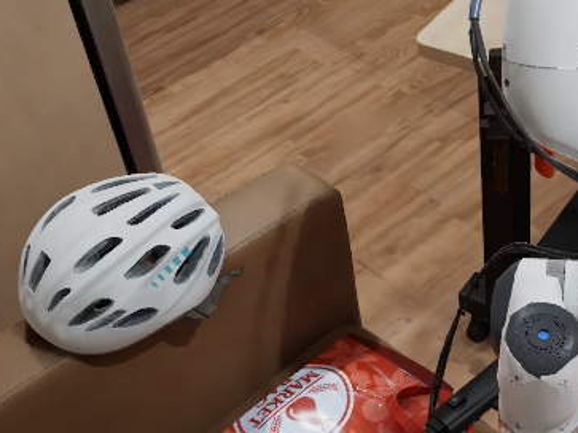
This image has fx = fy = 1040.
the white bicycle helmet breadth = 24.2 centimeters
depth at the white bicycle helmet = 117.3 centimeters
